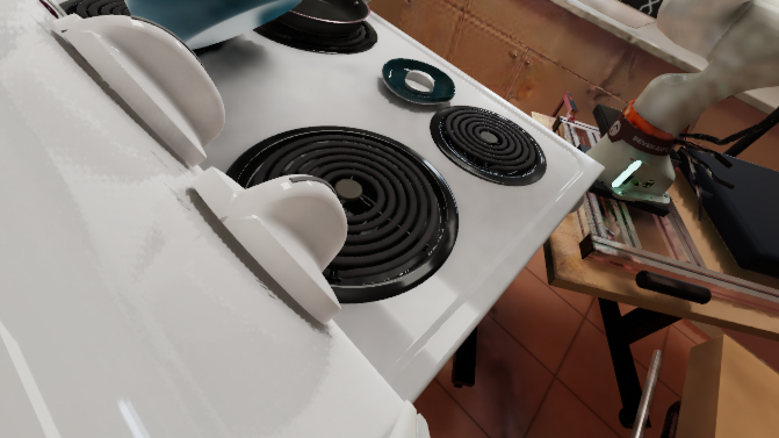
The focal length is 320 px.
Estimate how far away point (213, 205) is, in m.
0.07
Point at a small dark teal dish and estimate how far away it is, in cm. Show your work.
Position in the image: (446, 91)
Opposite edges: (382, 71), (454, 92)
Size in pixels = sqrt((454 - 382)**2 + (92 - 71)**2) = 75 px
Real size ~ 12.4 cm
Depth = focal length * real size / size in pixels = 320 * 12.4 / 75 = 52.9 cm
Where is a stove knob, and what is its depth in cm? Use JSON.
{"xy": [294, 214], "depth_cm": 7.4}
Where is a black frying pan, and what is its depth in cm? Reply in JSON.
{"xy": [338, 2], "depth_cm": 65.7}
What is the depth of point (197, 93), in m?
0.11
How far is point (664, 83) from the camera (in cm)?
61.5
